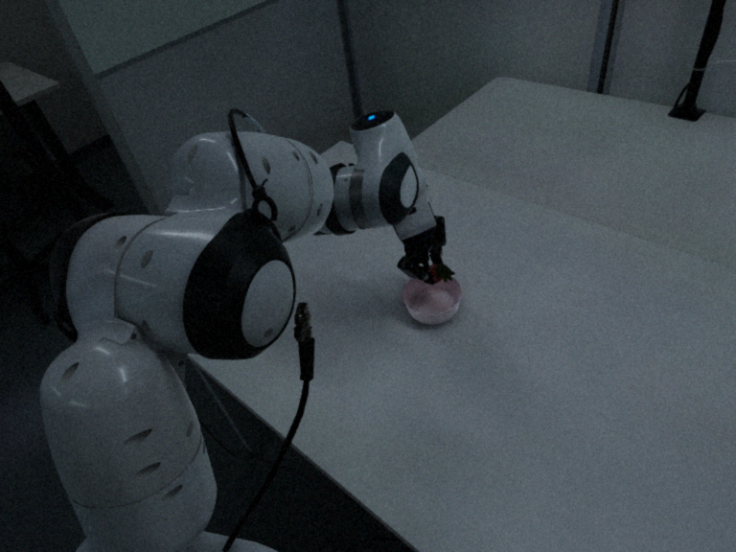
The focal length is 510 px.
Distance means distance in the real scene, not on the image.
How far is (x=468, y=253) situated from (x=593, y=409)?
43.9 centimetres

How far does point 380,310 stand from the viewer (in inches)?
42.26

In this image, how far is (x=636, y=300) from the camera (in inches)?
38.99

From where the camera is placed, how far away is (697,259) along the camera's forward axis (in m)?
1.042

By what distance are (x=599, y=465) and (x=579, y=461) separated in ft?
0.093

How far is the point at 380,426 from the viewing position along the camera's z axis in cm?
87.8

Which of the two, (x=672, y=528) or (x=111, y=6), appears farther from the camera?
(x=111, y=6)

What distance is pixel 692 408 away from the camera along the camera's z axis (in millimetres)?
818

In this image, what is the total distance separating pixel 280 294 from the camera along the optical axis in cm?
39.0

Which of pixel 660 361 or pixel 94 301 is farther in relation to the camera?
pixel 660 361

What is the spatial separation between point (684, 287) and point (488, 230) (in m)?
0.413

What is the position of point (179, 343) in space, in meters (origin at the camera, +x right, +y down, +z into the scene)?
(-0.145, 0.052, 0.394)

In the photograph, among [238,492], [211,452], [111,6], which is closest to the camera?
[111,6]

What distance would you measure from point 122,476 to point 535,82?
171.8 centimetres

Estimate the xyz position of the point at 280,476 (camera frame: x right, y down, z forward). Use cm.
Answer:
(-28.2, 64.6, 165.3)

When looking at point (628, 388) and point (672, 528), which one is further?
point (628, 388)

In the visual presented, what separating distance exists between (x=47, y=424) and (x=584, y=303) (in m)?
0.912

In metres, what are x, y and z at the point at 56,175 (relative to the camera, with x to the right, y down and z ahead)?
(-0.607, -0.195, 0.999)

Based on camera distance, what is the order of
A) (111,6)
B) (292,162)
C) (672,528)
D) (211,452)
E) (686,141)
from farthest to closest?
(211,452) > (111,6) > (686,141) > (672,528) > (292,162)

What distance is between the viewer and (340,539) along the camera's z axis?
1487 millimetres

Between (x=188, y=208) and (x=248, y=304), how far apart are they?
120 millimetres

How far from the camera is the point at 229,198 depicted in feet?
1.426

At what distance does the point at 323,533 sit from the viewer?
150.6 cm
